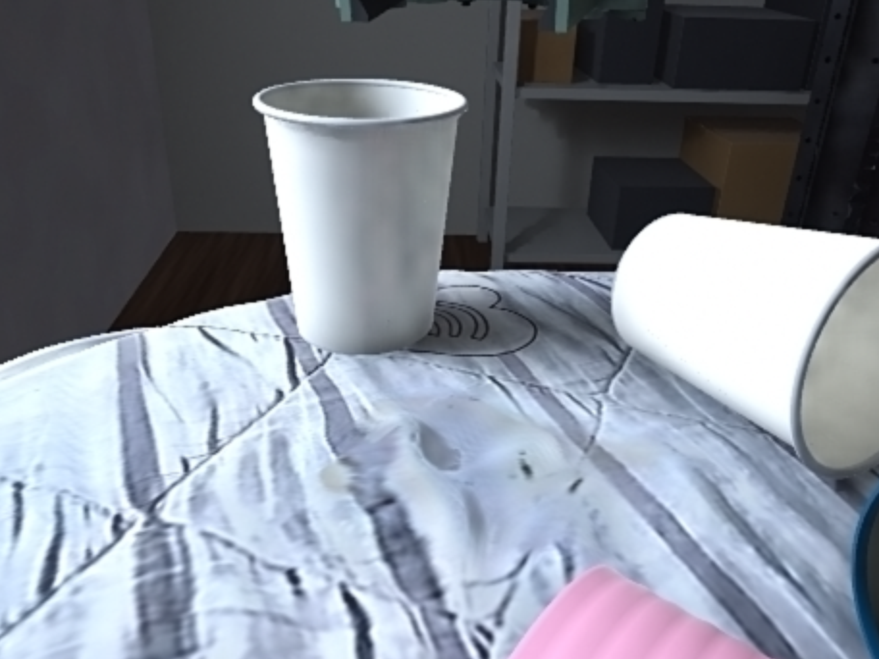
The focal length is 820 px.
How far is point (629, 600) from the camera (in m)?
0.110
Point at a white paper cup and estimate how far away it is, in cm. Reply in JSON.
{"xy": [808, 334], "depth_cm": 20.7}
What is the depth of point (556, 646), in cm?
10.0
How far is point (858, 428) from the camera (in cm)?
25.3
